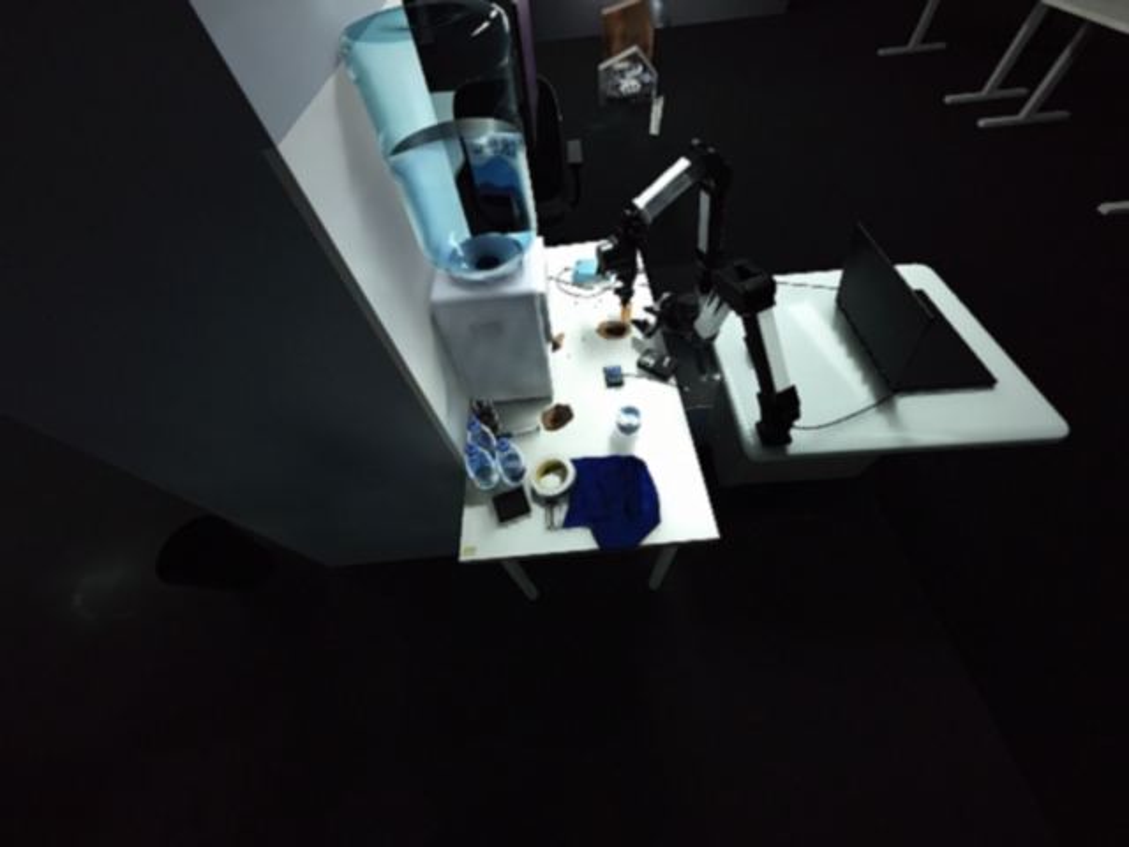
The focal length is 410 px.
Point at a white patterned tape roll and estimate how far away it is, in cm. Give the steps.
Position in the image: (568, 480)
Edge pixels: (553, 453), (553, 499)
Span in the image = 499 - 453 = 46 px
Real span ≈ 12.0 cm
Depth = focal length * real span / span in the image = 410 * 12.0 / 46 = 107.0 cm
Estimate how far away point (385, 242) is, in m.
0.716
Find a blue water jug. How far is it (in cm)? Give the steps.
Position in the image: (459, 191)
Edge pixels: (379, 150), (523, 126)
Span in the image = sqrt((523 - 379)^2 + (150 - 126)^2) = 146 px
Real span ≈ 24.9 cm
Depth = focal length * real span / span in the image = 410 * 24.9 / 146 = 69.9 cm
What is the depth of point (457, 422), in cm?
104.0
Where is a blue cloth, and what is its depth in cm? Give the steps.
Position in the image: (613, 480)
Edge pixels: (611, 455), (611, 550)
Span in the image = 550 - 455 = 95 px
Real span ≈ 23.9 cm
Depth = focal length * real span / span in the image = 410 * 23.9 / 95 = 103.1 cm
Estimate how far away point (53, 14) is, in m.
0.362
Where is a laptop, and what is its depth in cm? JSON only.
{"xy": [916, 344], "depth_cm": 93.5}
